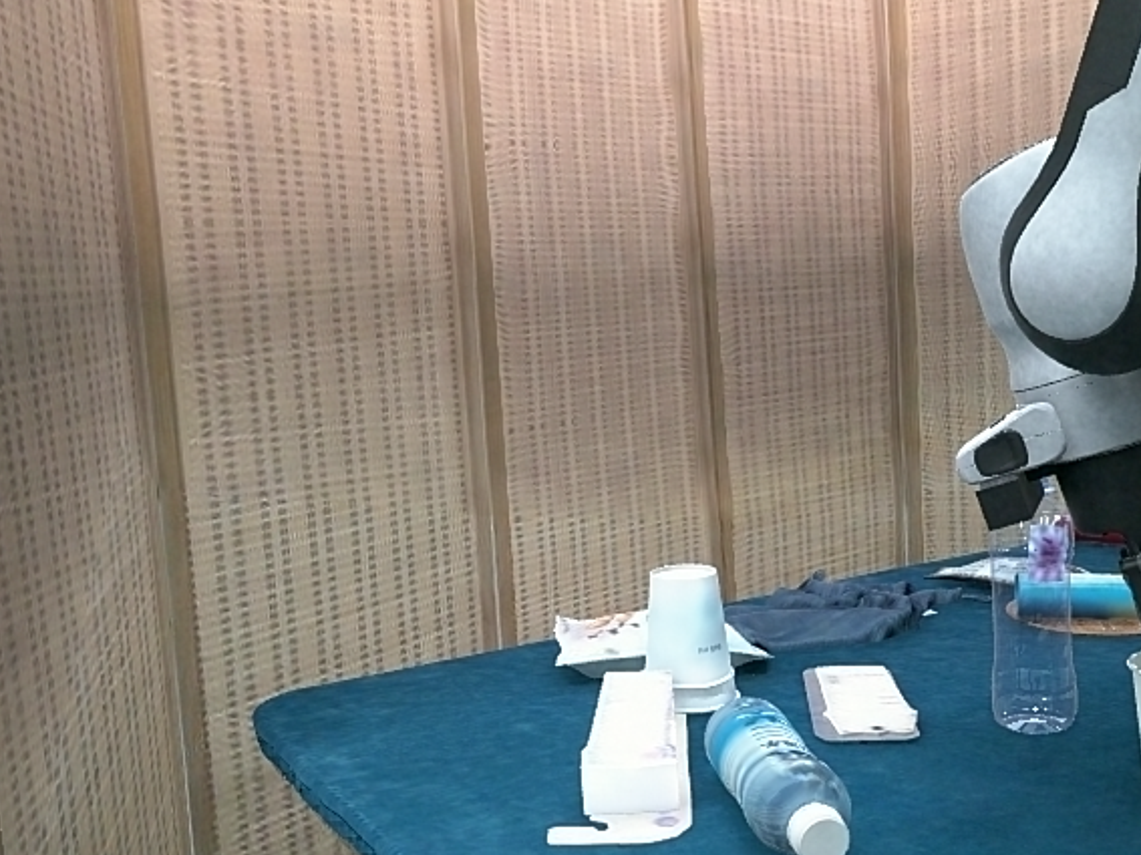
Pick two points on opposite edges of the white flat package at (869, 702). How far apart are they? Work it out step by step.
Actual span ≈ 7.1 cm
Opposite edges: (809, 704), (905, 701)
Apparent span = √((905 − 809)² + (704 − 701)²) = 96 px
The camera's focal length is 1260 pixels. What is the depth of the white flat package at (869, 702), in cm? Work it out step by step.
Depth = focal length × actual span ÷ apparent span = 1260 × 7.1 ÷ 96 = 93.2 cm
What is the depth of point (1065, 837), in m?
0.721
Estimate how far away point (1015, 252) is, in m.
0.630
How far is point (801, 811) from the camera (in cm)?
68.4
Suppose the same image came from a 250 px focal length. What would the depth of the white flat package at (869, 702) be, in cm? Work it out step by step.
Depth = focal length × actual span ÷ apparent span = 250 × 7.1 ÷ 96 = 18.5 cm
